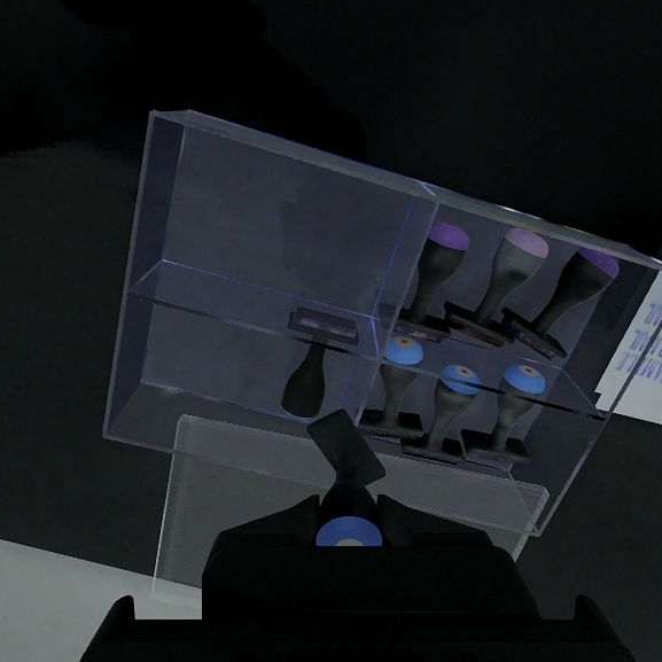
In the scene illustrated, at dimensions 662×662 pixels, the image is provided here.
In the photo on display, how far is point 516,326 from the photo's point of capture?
275 millimetres

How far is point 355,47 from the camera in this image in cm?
24.2

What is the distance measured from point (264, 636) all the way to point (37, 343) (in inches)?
10.29

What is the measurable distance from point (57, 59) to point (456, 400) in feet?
0.842

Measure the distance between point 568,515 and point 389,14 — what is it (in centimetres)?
32.0

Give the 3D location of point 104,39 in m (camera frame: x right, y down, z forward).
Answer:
(-0.102, -0.132, 0.241)

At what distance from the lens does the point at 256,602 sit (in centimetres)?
11.3

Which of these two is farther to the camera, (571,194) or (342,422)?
(571,194)

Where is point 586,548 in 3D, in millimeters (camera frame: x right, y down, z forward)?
(177, 151, 368)

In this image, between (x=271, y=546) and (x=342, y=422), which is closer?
(x=271, y=546)

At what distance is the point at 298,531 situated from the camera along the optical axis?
136 millimetres

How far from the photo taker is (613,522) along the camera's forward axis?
359mm

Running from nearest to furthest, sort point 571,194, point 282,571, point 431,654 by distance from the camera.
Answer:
point 431,654 < point 282,571 < point 571,194

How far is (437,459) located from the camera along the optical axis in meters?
0.314

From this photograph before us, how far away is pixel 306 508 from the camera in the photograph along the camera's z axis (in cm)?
16.6

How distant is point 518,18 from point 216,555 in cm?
24.9

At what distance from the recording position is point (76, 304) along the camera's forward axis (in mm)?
295
